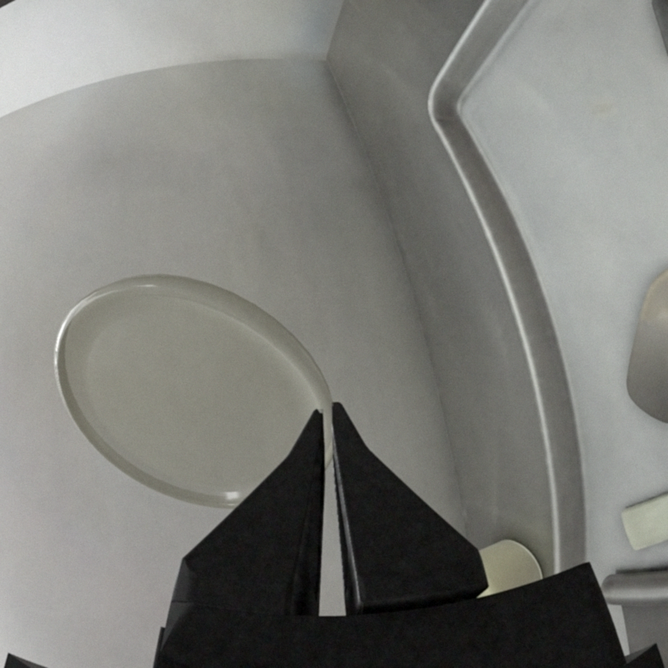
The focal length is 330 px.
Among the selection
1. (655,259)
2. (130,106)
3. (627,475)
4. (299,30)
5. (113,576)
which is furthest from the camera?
(299,30)

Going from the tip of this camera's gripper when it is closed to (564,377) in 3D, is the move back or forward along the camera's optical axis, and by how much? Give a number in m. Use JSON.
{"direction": "forward", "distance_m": 0.087}

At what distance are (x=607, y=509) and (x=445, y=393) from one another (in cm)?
22.7

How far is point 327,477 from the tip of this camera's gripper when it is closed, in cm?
27.6

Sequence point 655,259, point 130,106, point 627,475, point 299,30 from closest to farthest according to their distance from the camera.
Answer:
point 655,259 → point 627,475 → point 130,106 → point 299,30

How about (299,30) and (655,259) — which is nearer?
(655,259)

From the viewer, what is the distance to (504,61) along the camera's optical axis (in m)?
0.179

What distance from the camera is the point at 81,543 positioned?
26.2 cm

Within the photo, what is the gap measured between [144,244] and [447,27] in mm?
427

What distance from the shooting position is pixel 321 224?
42.9 centimetres

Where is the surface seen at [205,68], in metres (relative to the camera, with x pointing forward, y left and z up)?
(0.455, 0.243, 0.501)

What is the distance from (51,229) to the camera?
332mm

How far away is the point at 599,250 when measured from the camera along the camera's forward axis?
0.526 feet

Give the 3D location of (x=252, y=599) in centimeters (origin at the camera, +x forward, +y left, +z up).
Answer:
(3.6, 1.2, -3.8)

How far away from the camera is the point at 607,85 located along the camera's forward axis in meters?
0.113

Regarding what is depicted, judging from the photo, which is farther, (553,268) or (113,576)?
(113,576)

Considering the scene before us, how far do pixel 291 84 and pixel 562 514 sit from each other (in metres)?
0.707

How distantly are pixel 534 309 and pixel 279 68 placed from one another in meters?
0.619

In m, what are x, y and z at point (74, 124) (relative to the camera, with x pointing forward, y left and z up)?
(0.370, 0.448, 0.362)

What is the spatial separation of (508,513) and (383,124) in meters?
0.490

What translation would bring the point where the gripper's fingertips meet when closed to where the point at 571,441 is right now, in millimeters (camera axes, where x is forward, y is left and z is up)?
(78, -176, -49)

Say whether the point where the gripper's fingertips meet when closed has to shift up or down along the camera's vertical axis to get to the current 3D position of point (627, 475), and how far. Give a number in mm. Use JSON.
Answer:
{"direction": "down", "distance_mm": 65}

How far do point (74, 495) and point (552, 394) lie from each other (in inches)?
19.26

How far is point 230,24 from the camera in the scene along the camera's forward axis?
15.64 inches

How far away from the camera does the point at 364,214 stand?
0.448 meters

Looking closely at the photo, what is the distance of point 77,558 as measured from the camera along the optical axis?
25.4 cm

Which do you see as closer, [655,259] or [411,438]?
[655,259]
